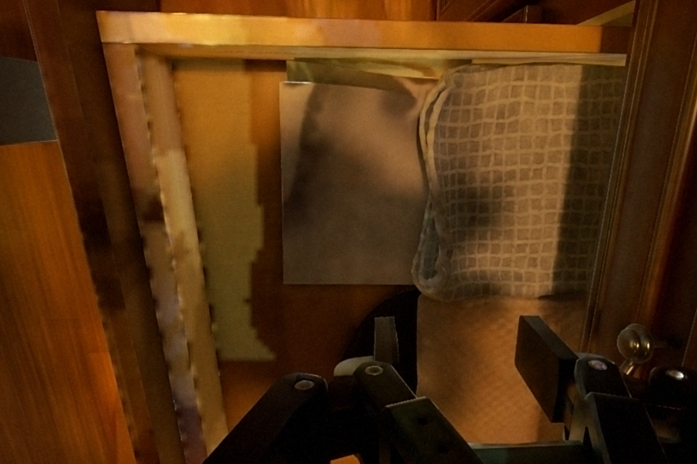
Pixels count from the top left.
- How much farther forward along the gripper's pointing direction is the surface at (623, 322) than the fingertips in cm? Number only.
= 9.8
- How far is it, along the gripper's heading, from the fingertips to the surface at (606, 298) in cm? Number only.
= 12.2
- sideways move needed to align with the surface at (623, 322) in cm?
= right by 12.9
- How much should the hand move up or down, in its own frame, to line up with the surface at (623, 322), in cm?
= down by 4.0
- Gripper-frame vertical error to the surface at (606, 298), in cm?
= down by 3.3
